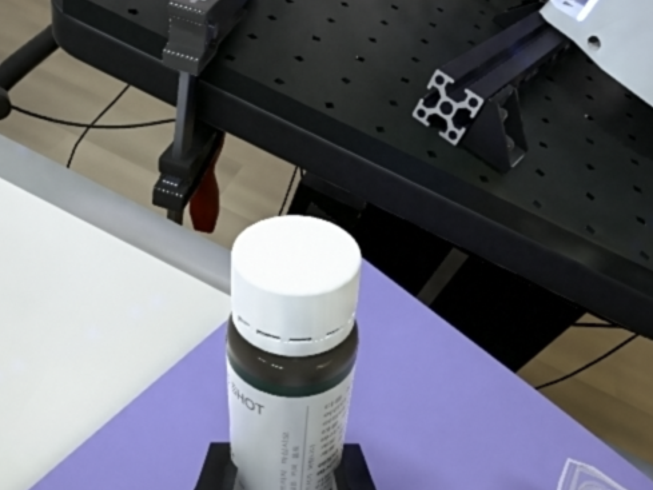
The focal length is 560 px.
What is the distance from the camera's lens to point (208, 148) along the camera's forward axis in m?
0.375

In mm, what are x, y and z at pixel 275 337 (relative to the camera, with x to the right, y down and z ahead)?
(-8, 14, 88)

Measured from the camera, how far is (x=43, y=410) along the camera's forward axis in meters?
0.207

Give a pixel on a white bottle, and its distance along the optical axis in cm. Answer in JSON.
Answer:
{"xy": [281, 450], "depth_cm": 10.2}

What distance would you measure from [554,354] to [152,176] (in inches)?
39.98

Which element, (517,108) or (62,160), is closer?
(517,108)

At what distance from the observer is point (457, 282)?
0.410m

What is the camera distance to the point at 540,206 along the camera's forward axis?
0.305 meters

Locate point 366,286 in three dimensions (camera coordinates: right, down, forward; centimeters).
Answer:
(2.0, 2.2, 29.7)

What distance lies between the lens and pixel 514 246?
0.313 m

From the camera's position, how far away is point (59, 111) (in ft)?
4.420

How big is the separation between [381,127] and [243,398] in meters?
0.231

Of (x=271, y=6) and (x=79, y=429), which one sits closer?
(x=79, y=429)

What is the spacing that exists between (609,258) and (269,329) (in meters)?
0.263

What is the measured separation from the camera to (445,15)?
1.400 feet

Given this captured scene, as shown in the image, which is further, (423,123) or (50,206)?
(423,123)

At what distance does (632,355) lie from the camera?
1.413 metres

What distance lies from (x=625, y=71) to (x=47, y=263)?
0.334 m
